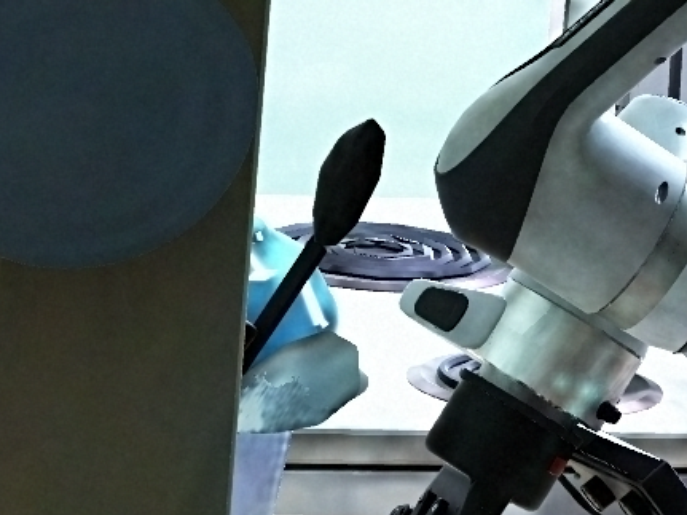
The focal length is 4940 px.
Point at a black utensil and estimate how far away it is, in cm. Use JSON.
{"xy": [359, 160], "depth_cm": 275.8}
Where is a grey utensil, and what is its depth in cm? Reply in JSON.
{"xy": [316, 381], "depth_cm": 270.5}
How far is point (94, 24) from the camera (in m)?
1.910
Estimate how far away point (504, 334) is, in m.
2.694
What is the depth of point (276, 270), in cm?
352.1
